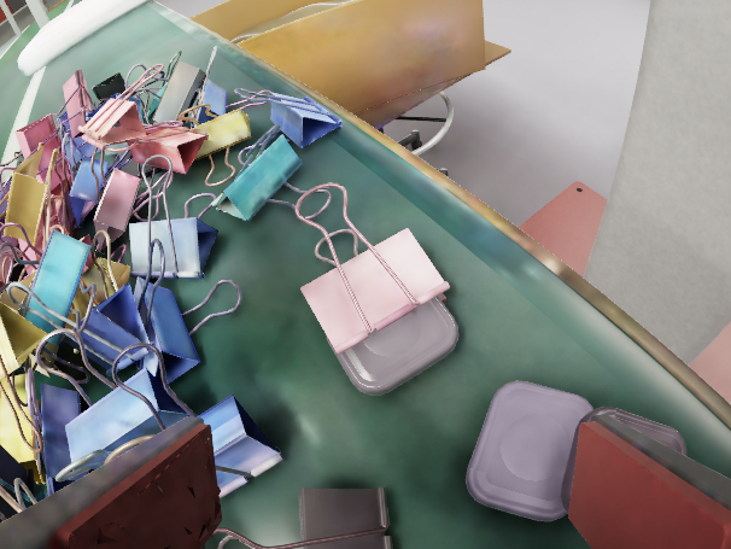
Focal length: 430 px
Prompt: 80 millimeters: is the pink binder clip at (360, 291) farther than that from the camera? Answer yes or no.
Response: Yes.

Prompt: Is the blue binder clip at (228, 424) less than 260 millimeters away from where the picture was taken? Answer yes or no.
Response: Yes.

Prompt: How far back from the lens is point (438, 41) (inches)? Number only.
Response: 31.2

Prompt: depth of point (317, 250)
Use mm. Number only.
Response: 215

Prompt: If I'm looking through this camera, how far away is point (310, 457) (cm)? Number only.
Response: 15.7

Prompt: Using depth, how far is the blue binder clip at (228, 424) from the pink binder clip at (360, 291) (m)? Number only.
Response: 0.073

